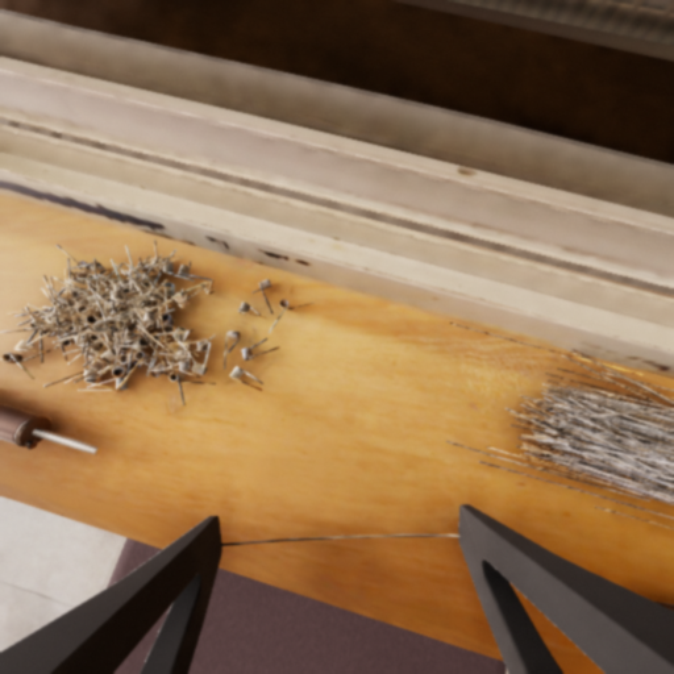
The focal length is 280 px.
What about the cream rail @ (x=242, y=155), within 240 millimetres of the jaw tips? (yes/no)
yes

